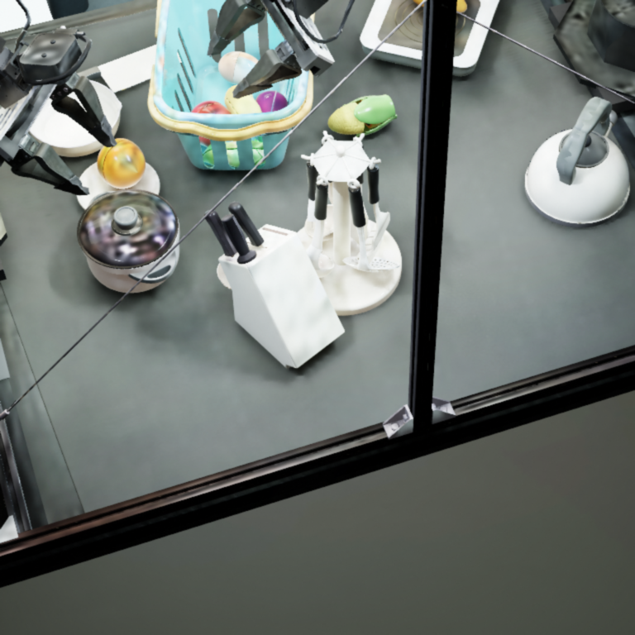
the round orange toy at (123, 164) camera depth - 1.88 meters
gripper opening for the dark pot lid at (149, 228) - 0.12 meters
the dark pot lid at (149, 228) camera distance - 1.80 meters
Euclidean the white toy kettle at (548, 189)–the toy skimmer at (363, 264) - 0.26 meters
